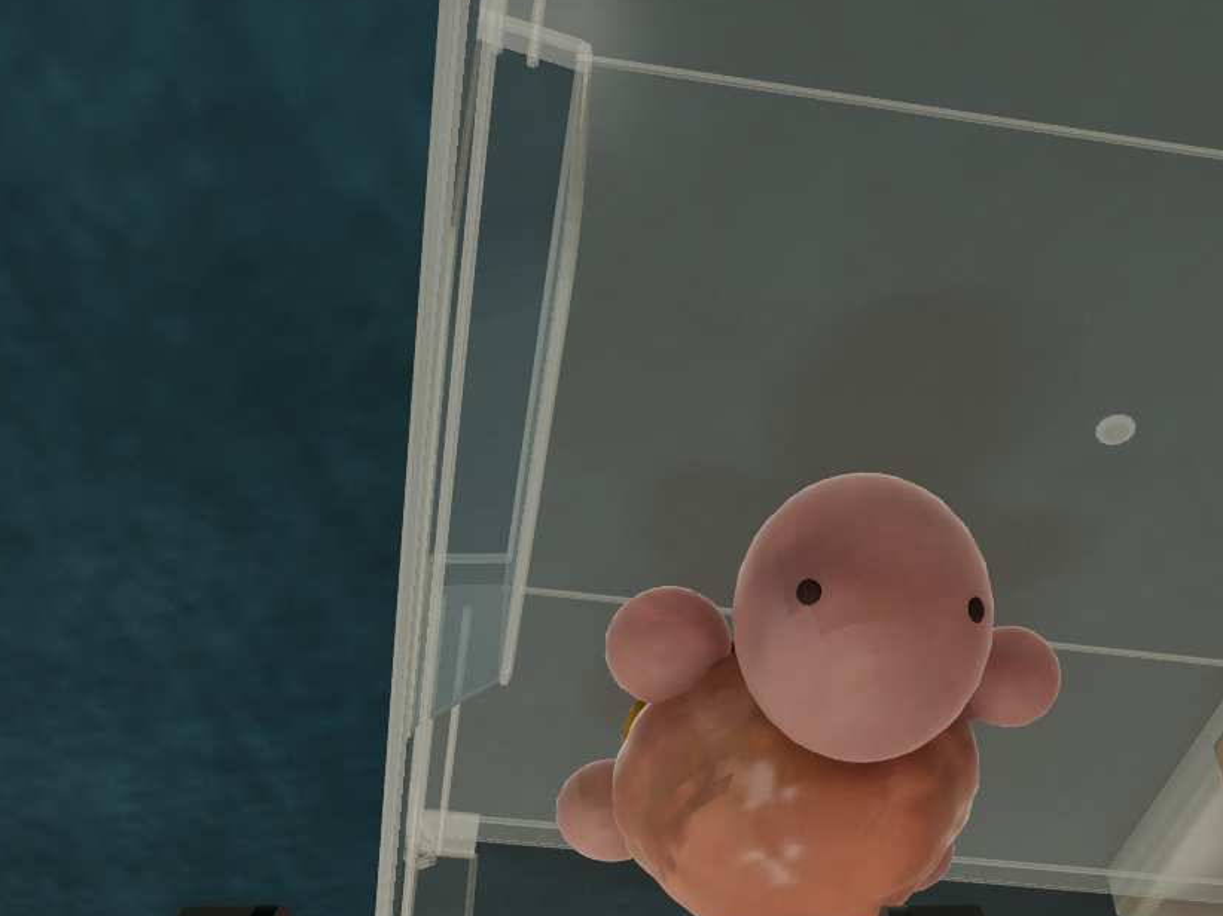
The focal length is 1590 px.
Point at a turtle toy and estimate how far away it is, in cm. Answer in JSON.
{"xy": [719, 779], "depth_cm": 19.3}
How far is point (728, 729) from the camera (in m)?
0.192
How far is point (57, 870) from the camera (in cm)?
26.3
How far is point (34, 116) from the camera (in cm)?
16.2
